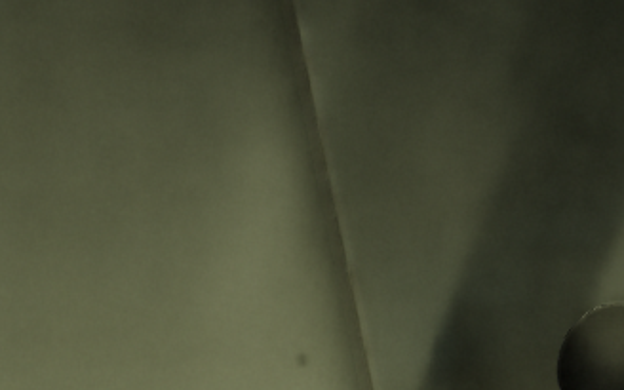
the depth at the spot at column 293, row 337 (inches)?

Somewhere near 6.6 in.

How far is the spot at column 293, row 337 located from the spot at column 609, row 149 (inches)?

Looks like 1.9 in.

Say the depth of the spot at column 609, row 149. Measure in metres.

Roughly 0.154 m from the viewpoint.

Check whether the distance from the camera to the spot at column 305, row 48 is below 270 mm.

Yes.

